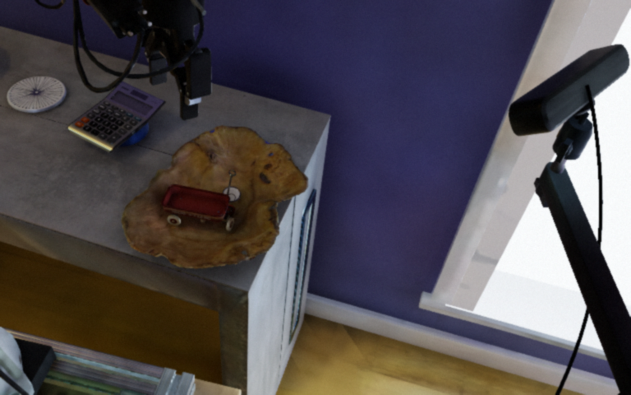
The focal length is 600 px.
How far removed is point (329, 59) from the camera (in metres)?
1.15

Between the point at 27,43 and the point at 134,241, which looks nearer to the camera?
the point at 134,241

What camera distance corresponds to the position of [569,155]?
1.865 ft

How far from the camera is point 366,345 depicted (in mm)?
1702

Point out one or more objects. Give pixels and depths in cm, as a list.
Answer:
- red toy wagon (172, 197): 95.5 cm
- white circular disc (37, 91): 114.5 cm
- calculator (117, 108): 108.2 cm

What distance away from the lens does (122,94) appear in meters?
1.11

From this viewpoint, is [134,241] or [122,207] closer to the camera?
[134,241]

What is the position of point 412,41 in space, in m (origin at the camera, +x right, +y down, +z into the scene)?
(0.173, -0.277, 1.075)

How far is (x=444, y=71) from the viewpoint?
110.0 cm

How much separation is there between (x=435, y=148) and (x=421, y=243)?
0.972ft

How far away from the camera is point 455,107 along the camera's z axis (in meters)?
1.15

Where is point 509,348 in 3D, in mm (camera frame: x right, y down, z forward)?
(528, 409, 1639)

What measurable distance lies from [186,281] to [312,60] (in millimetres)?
496

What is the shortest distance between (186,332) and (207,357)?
0.10 meters

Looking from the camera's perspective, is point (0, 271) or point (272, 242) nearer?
point (272, 242)

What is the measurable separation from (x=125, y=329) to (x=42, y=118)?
2.506 feet

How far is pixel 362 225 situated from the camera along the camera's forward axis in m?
1.45

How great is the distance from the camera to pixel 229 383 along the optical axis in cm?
113.2
